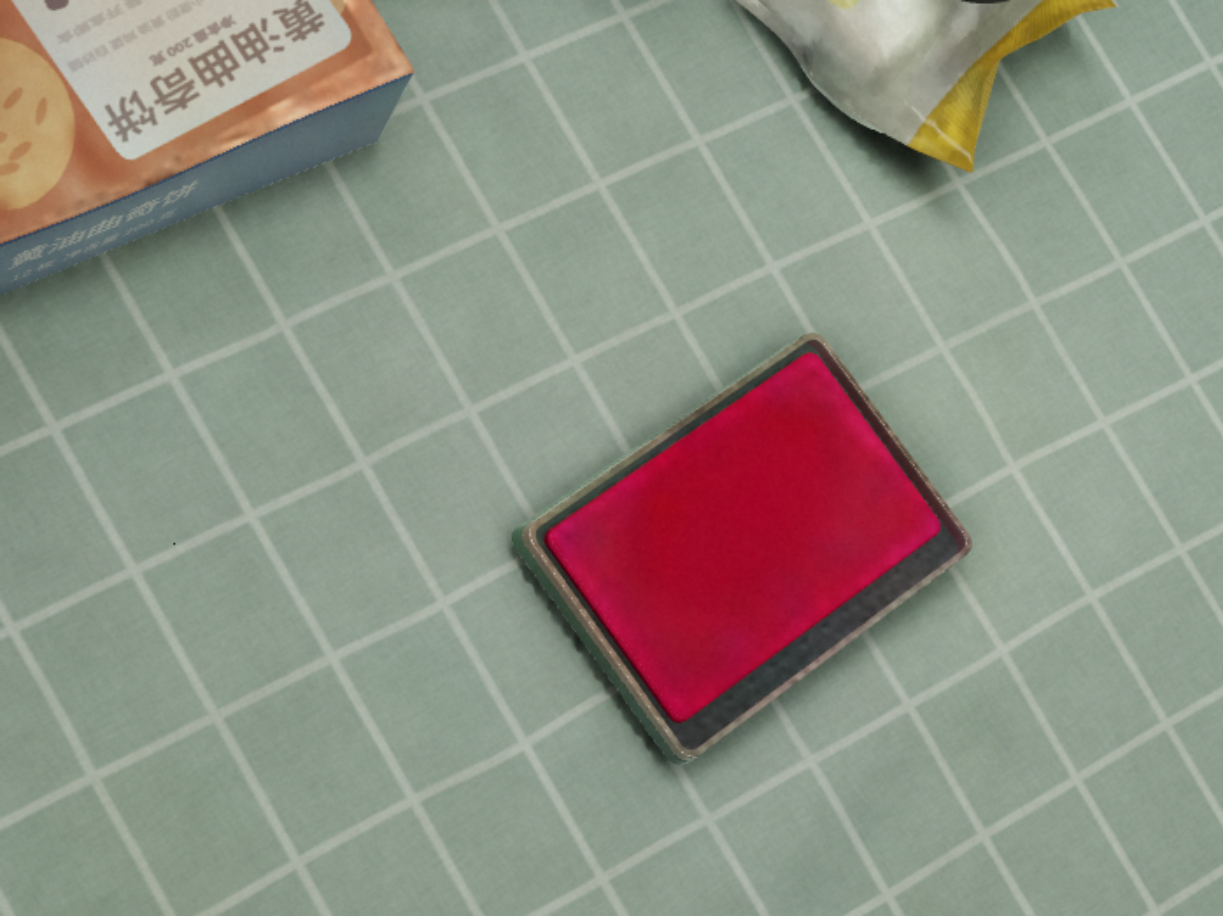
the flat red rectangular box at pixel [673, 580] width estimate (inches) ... 3.3
